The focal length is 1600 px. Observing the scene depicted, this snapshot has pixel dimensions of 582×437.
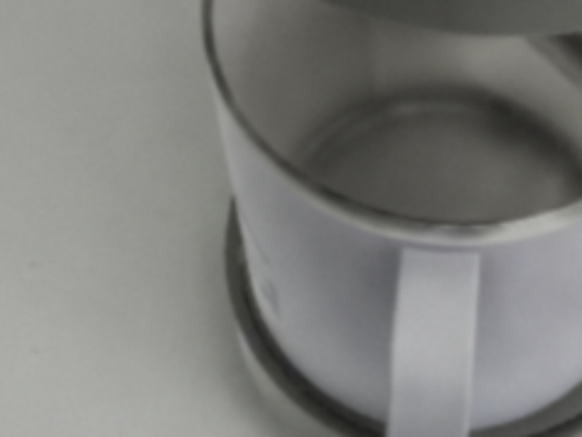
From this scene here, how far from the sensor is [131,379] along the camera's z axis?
0.387 metres

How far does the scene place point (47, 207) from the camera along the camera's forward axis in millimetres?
410

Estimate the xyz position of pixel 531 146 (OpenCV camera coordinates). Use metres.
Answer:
(0.056, -0.017, 0.370)

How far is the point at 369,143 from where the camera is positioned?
0.373m

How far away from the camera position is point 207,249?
0.401m

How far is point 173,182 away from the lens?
410mm

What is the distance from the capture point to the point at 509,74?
1.192 feet

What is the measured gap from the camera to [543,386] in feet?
1.077

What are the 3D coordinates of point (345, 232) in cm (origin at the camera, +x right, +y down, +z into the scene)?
(0.9, 0.2, 26.8)

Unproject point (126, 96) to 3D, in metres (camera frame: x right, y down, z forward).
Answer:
(-0.043, -0.032, 0.423)

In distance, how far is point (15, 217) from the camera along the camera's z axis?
0.409 m

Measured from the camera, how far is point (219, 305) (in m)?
0.394

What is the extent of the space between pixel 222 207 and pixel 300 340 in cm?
8.5
